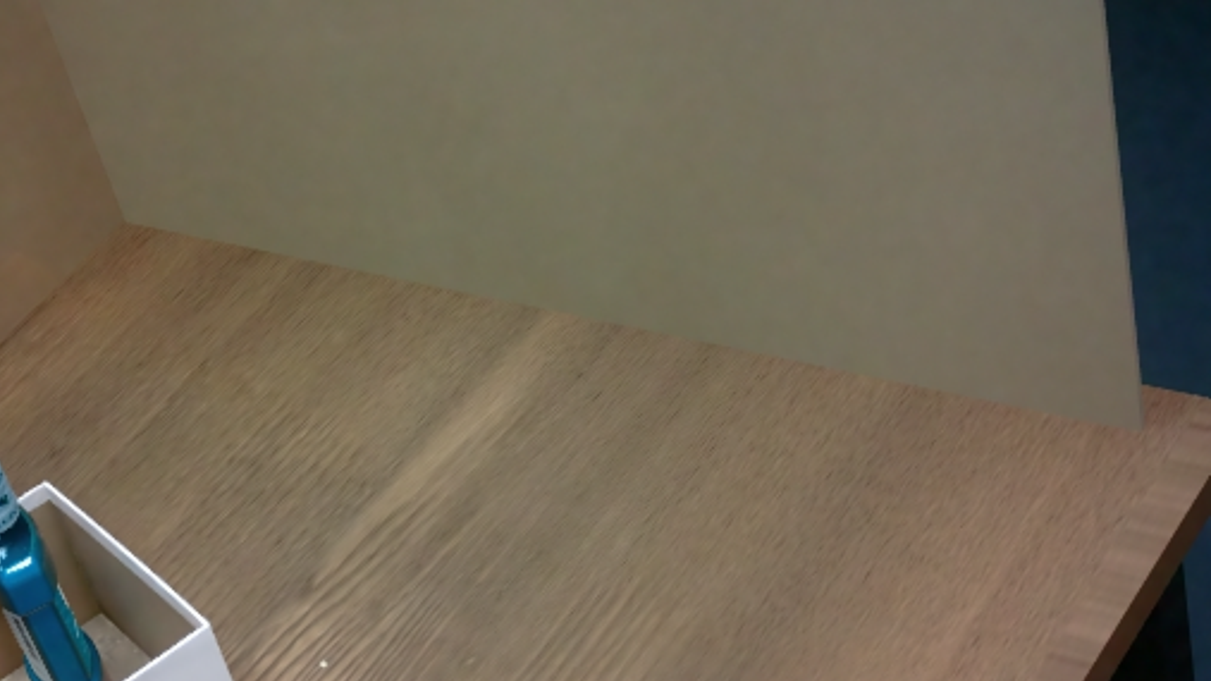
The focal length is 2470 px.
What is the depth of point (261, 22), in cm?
156.2
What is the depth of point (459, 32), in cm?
146.2
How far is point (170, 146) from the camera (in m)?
1.704
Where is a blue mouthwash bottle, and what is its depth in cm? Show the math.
Location: (39, 632)
Edges: (12, 627), (66, 600)
Apparent size = √((66 − 12)² + (627 − 600)²) = 60 px
Physical size ≈ 3.2 cm
Depth = focal length × physical size ÷ apparent size = 2470 × 3.2 ÷ 60 = 131.7 cm
